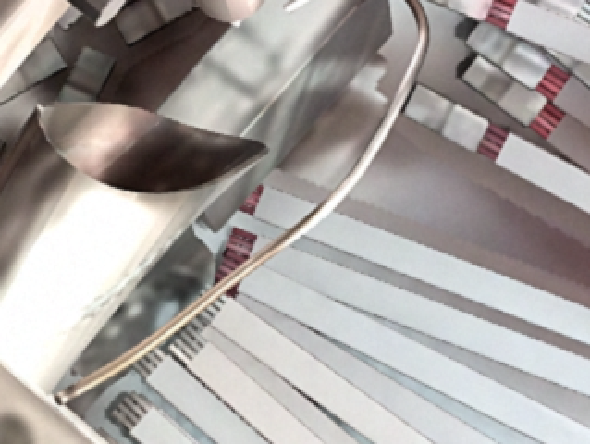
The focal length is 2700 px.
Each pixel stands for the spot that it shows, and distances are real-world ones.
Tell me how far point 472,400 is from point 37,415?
146 mm

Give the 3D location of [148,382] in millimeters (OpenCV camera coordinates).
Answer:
(-26, 29, 492)

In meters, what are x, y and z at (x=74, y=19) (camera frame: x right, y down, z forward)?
(-0.040, -0.037, 0.501)

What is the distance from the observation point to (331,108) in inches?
19.75

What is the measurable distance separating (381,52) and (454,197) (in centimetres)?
3.0

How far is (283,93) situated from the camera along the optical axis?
460 mm

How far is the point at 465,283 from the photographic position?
491 millimetres

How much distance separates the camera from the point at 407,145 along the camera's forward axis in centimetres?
49.9

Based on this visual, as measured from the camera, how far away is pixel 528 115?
1.616 feet

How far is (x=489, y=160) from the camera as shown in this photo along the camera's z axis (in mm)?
498

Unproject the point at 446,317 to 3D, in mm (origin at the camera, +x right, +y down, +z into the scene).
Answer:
(27, 17, 490)

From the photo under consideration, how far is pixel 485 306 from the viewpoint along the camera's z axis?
491mm

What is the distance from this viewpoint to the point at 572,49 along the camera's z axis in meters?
0.484

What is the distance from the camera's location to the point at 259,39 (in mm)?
460
